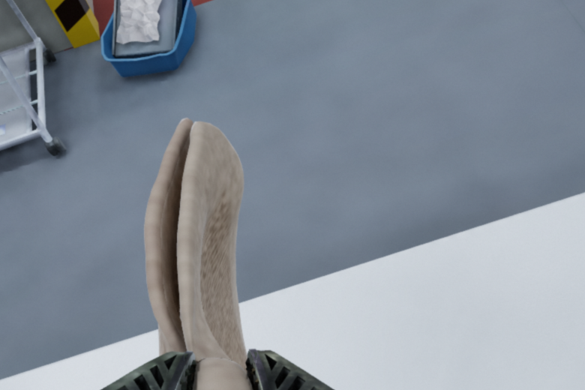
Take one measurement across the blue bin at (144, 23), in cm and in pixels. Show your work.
Physical size ≈ 25.5 cm
Edges: (105, 28), (195, 27)
Apparent size = √((195 - 105)² + (28 - 27)²) = 90 px
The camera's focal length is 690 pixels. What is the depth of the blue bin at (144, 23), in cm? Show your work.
Depth = focal length · physical size / apparent size = 690 · 25.5 / 90 = 195.5 cm
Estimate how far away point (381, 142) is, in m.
1.639
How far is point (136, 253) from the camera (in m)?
1.631
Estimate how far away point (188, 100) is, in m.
1.877
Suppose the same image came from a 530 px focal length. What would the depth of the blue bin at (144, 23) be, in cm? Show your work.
Depth = focal length · physical size / apparent size = 530 · 25.5 / 90 = 150.2 cm
